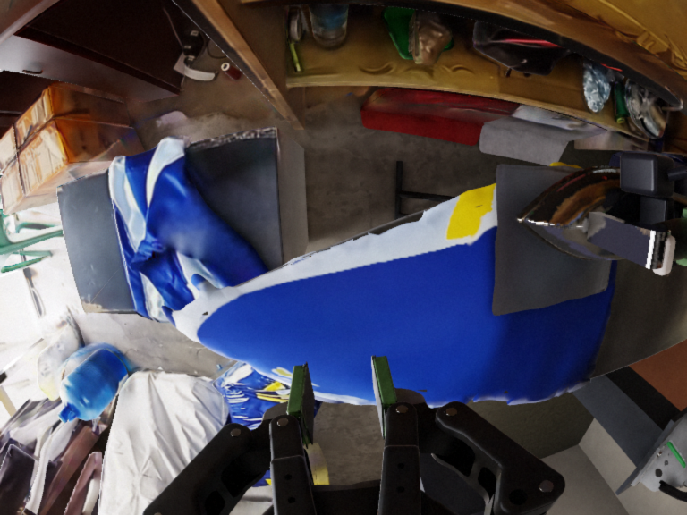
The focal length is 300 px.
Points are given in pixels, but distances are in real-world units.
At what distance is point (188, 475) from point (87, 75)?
0.874 m

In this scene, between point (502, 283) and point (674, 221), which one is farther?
point (502, 283)

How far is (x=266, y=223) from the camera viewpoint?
1.583ft

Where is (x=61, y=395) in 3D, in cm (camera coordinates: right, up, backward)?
(-122.0, -59.7, -81.2)

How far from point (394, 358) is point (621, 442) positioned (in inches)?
27.55

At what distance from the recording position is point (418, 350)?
0.294 metres

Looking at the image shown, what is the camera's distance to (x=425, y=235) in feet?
0.854

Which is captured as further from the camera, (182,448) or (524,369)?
(182,448)

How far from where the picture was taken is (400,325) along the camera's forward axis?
284 millimetres

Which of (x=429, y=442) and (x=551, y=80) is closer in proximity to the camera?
(x=429, y=442)

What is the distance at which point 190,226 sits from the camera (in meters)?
0.454

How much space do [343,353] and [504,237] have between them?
0.191 m

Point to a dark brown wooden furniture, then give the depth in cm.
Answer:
(71, 65), 38.2 cm

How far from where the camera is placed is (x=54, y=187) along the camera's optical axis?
24.53 inches

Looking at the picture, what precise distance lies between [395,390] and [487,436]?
0.158ft

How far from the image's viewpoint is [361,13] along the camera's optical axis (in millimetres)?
462

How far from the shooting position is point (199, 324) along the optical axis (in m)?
0.276

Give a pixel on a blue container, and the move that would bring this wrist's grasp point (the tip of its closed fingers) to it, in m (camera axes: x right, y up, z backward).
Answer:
(88,395), offset (-1.073, -0.518, -0.714)

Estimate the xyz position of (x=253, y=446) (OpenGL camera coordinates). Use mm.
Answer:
(-35, -74, -99)
